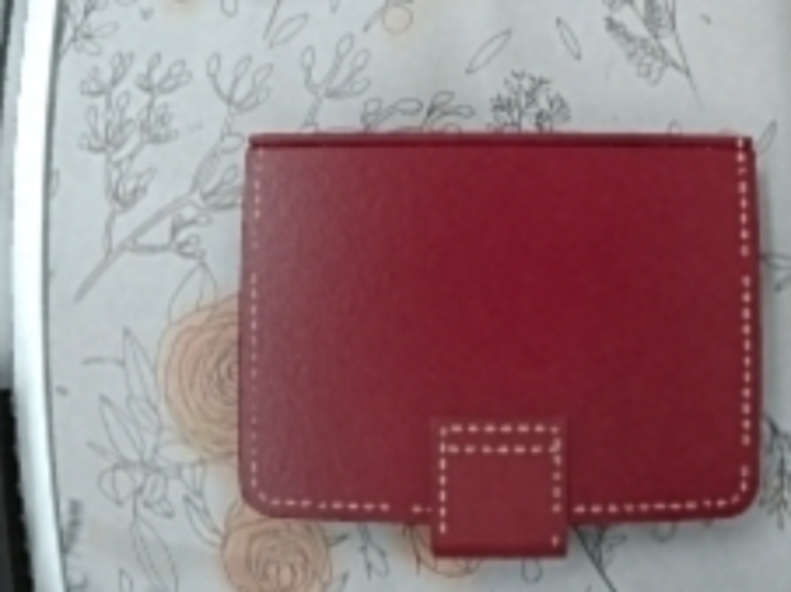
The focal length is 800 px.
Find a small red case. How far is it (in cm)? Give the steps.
Pixel: (547, 338)
Edges: (238, 345), (762, 345)
Span in the image = 762 - 238 = 524 px
Actual span ≈ 10.5 cm
Depth = focal length × actual span / span in the image = 800 × 10.5 / 524 = 16.0 cm
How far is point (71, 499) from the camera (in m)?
0.166
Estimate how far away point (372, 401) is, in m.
0.153
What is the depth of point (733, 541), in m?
0.164
